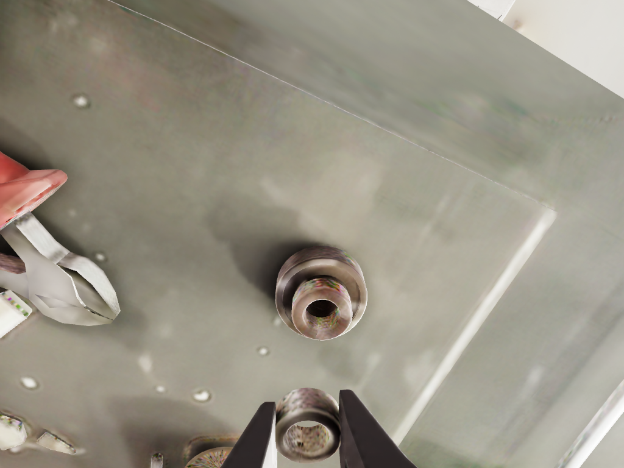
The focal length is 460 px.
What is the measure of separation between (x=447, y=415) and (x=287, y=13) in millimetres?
160

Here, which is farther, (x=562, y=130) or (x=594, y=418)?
(x=594, y=418)

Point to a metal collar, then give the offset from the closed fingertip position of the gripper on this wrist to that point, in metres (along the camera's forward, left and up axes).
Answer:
(307,406), offset (-0.006, 0.000, 0.005)

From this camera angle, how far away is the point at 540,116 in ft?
0.480

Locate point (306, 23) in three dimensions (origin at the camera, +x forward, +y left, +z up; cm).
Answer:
(13.5, 0.2, 6.1)

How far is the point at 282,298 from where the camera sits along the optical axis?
151 mm

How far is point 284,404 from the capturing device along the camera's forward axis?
107mm

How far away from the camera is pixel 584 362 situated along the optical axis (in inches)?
7.03

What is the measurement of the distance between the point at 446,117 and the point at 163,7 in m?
0.090

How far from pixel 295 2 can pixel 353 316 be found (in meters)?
0.098

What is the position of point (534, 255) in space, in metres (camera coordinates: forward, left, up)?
(0.161, -0.077, -0.008)

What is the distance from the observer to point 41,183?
0.129 meters

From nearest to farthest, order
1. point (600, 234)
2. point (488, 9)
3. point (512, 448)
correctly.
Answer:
point (600, 234) < point (512, 448) < point (488, 9)

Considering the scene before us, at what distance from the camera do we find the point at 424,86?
0.464ft

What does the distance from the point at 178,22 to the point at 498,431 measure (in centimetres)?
19.2

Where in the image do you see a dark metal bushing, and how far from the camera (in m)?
(340,323), 0.145 m

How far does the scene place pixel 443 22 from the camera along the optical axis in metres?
0.138

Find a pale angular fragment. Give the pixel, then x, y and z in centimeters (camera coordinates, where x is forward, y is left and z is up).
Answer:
[48,443], at (18.2, 10.4, -8.2)

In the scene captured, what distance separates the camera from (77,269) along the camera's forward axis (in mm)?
141

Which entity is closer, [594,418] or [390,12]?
[390,12]

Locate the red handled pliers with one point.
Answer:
[46,279]
